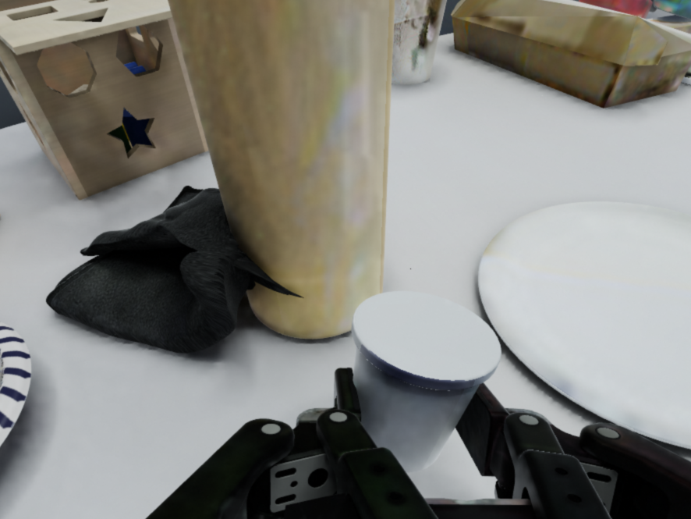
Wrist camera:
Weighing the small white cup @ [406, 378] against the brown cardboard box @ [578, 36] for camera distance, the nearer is the small white cup.
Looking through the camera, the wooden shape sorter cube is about 28.3 cm away.
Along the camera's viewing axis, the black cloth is 26.2 cm out.
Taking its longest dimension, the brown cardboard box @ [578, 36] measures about 28.9 cm.
